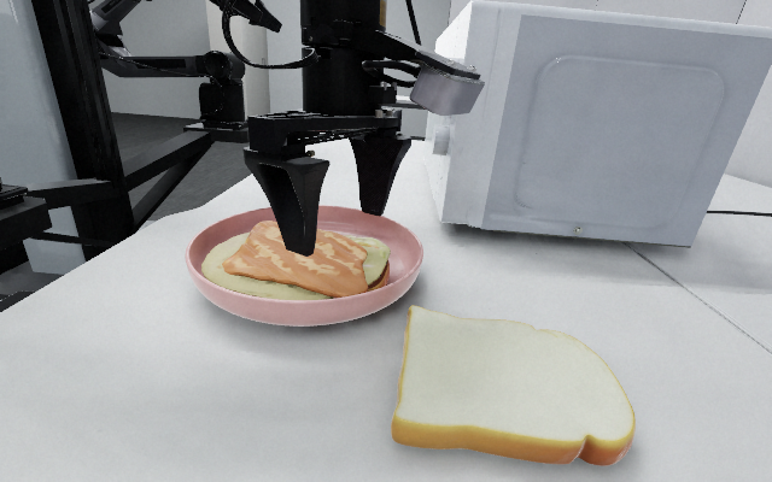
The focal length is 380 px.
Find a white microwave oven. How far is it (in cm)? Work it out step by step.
Position in the image: (631, 153)
Opposite edges: (585, 238), (606, 12)
Apparent size = √((606 − 585)² + (238 − 12)²) = 227 px
True size ≈ 24.2 cm
Distance = focal length × true size / apparent size = 380 × 24.2 / 227 = 40.5 cm
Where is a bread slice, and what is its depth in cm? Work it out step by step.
Position in the image: (551, 393)
Opposite edges: (399, 374), (631, 408)
Apparent size = √((631 − 399)² + (408 − 374)²) = 234 px
True size ≈ 13.1 cm
Distance = focal length × true size / apparent size = 380 × 13.1 / 234 = 21.3 cm
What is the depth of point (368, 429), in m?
0.210
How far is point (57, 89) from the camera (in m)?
0.578
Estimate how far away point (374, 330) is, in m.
0.291
